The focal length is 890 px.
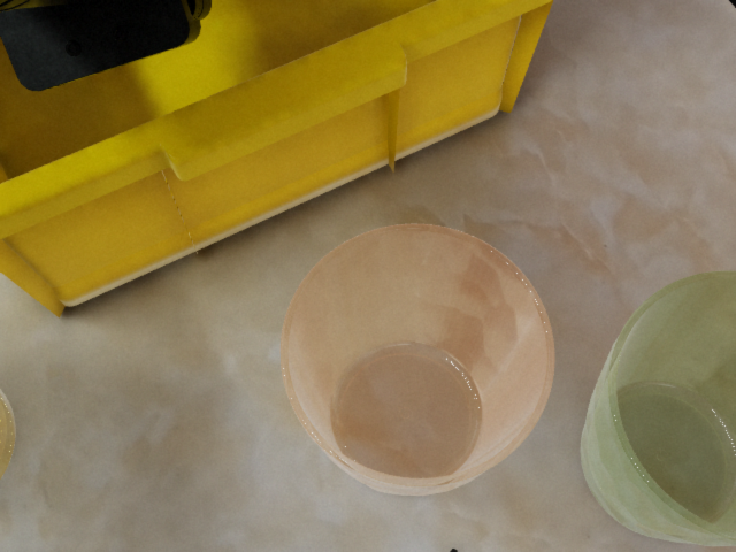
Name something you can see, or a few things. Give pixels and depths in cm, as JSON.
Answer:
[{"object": "translucent orange cup", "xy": [419, 324], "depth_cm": 34.7}]

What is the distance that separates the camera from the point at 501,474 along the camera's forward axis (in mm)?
346

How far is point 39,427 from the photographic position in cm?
35.3

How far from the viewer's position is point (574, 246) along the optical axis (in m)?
0.384

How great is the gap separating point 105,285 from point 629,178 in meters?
0.234

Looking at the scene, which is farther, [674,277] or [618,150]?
[618,150]

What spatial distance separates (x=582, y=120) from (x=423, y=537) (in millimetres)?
201

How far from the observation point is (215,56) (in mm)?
414

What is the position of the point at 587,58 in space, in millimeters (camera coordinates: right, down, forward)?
(104, -104, 422)

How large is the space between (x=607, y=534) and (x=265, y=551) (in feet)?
0.428

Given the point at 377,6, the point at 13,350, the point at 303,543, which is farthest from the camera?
the point at 377,6

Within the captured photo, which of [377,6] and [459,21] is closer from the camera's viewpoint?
[459,21]

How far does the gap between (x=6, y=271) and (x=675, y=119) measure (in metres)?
0.296

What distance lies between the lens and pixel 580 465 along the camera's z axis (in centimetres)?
34.7

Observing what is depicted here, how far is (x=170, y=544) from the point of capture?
335 millimetres

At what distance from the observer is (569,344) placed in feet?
1.202

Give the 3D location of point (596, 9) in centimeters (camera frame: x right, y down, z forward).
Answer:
(11.2, -13.0, 43.3)

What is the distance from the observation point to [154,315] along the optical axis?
0.371 meters
